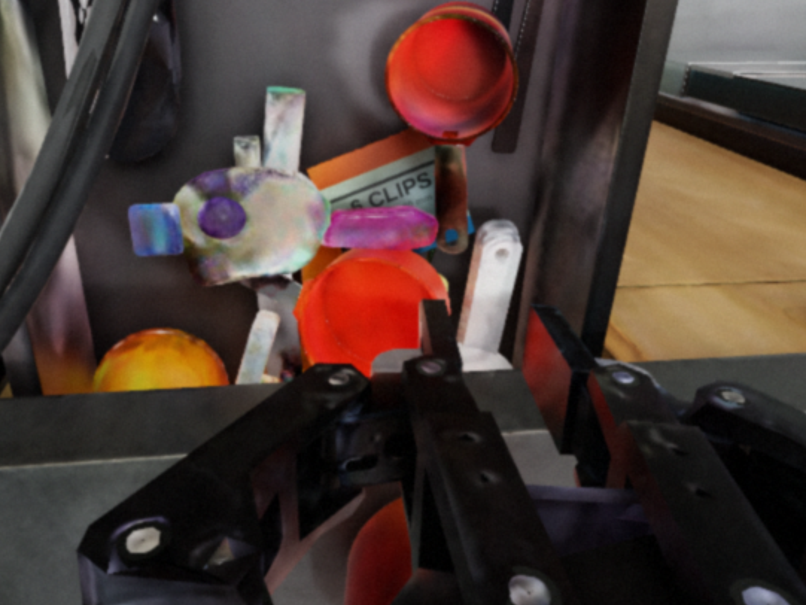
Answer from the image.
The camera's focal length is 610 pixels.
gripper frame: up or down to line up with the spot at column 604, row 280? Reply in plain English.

It's down.

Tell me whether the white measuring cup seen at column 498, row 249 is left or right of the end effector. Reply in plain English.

Right!

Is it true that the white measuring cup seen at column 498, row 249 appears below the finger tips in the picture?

No.

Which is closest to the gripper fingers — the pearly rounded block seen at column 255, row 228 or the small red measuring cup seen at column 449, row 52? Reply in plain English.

Closest is the pearly rounded block.

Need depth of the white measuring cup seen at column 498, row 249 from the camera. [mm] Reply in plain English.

About 313 mm from the camera.

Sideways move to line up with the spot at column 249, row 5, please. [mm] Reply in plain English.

About 92 mm left, I think.

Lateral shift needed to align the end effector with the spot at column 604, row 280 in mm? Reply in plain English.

Should be 76 mm right.

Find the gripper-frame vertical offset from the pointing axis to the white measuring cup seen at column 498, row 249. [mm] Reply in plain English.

It's 22 mm down.

